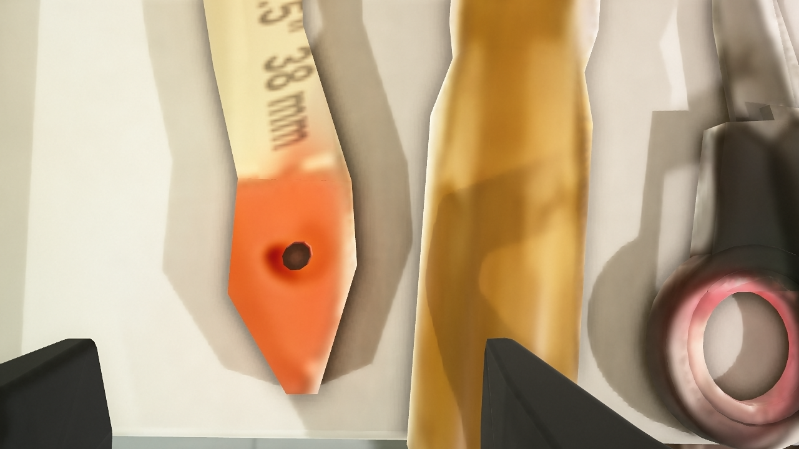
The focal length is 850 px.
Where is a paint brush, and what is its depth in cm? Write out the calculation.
Location: (280, 207)
Edge pixels: (236, 199), (352, 189)
Span in the image = √((352 - 236)² + (199 - 189)²) = 116 px
Physical span ≈ 2.0 cm
Distance from the camera = focal length · physical span / span in the image = 850 · 2.0 / 116 = 14.7 cm
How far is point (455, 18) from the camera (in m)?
0.145
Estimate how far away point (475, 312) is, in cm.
13.3
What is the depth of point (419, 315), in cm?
14.3
